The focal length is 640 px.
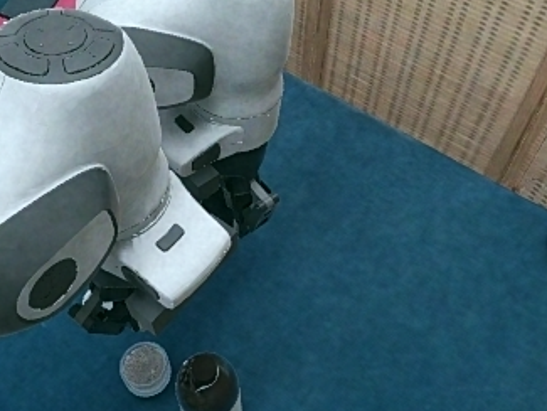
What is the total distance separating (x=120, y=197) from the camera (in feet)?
1.241

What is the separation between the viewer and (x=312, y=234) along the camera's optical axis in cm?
90.0

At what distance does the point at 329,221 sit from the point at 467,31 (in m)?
0.519

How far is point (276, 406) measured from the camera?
2.532ft

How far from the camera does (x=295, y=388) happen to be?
0.784 meters

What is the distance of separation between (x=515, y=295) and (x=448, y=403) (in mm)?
177

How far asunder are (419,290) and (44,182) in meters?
0.635

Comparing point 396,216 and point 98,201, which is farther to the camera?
point 396,216

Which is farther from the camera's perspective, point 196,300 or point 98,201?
point 196,300

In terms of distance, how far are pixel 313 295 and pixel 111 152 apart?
54.5cm

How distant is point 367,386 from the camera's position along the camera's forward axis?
788 mm

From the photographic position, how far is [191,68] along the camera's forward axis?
484mm

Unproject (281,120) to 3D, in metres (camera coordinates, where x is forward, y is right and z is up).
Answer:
(1.010, 0.012, 0.135)

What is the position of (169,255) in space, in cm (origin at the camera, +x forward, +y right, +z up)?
(42.0, -6.9, -3.3)

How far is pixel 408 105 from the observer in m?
1.427

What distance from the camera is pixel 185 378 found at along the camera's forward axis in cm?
61.4

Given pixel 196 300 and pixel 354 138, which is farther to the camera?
pixel 354 138

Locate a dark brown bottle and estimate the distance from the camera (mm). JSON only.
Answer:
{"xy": [197, 398], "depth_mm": 609}
